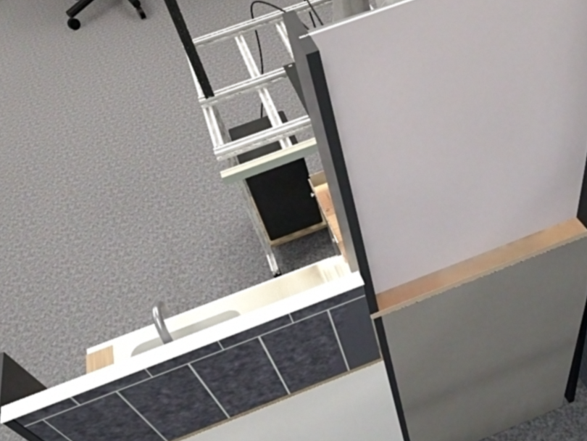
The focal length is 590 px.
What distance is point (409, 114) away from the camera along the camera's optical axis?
25.14 inches

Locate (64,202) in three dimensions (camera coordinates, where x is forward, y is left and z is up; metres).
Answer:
(2.180, 0.810, 0.062)

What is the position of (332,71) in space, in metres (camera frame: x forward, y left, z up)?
(0.580, -0.039, 0.145)

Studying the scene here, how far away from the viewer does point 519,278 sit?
85.5cm

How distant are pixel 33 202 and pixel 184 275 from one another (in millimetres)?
780

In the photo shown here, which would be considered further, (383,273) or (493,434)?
(493,434)

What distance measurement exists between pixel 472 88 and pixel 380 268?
10.82 inches

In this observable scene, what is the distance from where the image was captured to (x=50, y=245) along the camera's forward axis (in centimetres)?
203.4

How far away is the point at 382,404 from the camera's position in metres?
1.000

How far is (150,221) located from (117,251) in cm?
14.5

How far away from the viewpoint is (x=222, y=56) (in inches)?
103.67

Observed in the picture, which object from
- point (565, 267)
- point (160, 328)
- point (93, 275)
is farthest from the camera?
point (93, 275)

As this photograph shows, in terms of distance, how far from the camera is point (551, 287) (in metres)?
0.897

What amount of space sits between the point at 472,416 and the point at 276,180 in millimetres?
751

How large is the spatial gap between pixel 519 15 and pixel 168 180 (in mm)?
1672

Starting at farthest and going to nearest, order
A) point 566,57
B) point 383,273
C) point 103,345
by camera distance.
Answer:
point 103,345
point 383,273
point 566,57

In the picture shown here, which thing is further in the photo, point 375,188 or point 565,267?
point 565,267

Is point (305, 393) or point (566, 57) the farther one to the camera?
point (305, 393)

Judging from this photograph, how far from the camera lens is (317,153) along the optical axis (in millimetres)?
2036

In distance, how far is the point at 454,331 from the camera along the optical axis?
0.905 metres

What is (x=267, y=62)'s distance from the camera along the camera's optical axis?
2515 millimetres

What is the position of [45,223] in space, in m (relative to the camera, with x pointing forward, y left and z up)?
(2.121, 0.855, -0.015)

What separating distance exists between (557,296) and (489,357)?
0.163 metres
